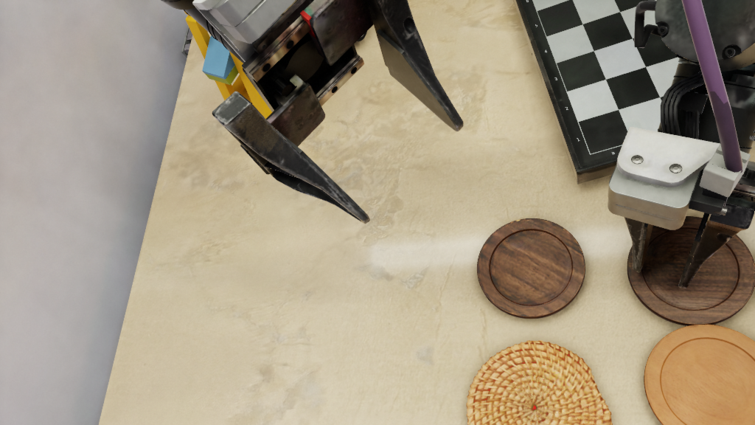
To grasp the dark brown wooden coaster at column 535, row 275, the gripper must open about 9.0 centimetres.
The distance from the camera to the dark brown wooden coaster at column 535, row 275 is 51.3 centimetres.
